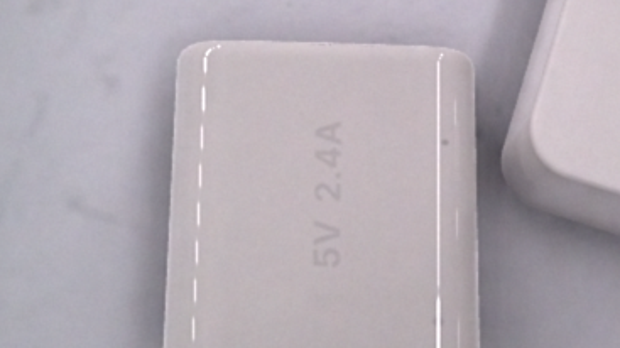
> Could you estimate how far the white usb wall charger at (282, 142) is from the camera?
In this image, the depth of the white usb wall charger at (282, 142) is roughly 17.6 cm.
> I'd like the distance from the camera to pixel (328, 39).
From where the picture was taken, pixel (328, 39) is about 20.9 cm away.
> Please determine how far apart pixel (53, 215) and pixel (179, 181) are.
A straight line from pixel (53, 215) to pixel (179, 181) would be 3.6 cm long.
